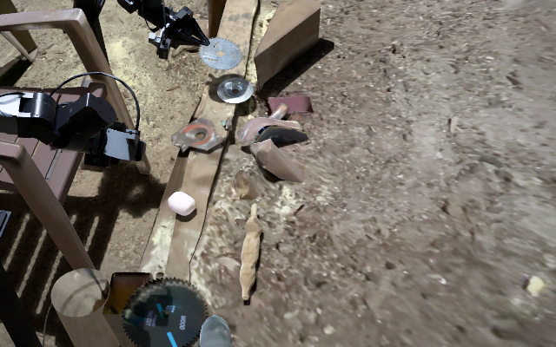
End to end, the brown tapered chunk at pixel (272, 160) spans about 0.13 meters.
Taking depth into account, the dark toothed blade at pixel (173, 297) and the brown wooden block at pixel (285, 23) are 0.83 meters apart.
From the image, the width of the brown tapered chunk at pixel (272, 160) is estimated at 0.06 meters.
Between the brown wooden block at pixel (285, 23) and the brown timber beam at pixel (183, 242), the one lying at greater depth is the brown wooden block.
